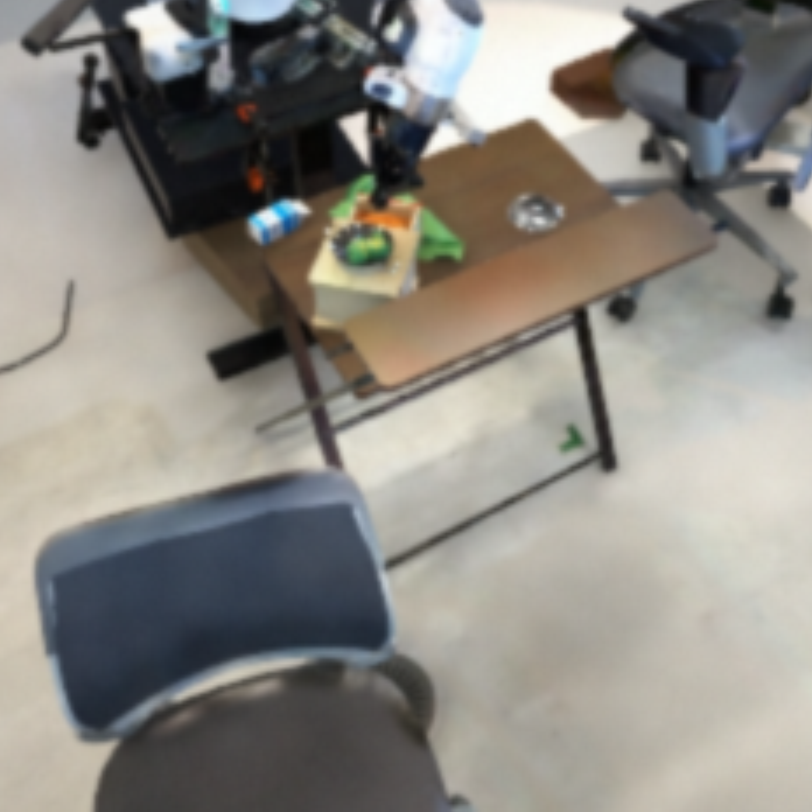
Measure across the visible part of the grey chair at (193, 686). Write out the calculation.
Actual span ≈ 44.7 cm
Edges: (67, 718), (395, 636)
Span in the image = √((395 − 67)² + (718 − 636)²) = 338 px
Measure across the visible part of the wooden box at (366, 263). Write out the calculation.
Actual span ≈ 16.3 cm
Edges: (315, 260), (416, 267)
Span in the image = √((416 − 315)² + (267 − 260)²) = 101 px
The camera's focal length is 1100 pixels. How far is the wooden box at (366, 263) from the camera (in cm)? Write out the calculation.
Distance from the camera = focal length × actual span ÷ span in the image = 1100 × 16.3 ÷ 101 = 177.5 cm
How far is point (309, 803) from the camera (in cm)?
156.4
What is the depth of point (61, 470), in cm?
245.6
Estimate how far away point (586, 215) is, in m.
2.021
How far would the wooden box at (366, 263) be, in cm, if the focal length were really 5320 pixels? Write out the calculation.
Distance from the camera = focal length × actual span ÷ span in the image = 5320 × 16.3 ÷ 101 = 858.6 cm
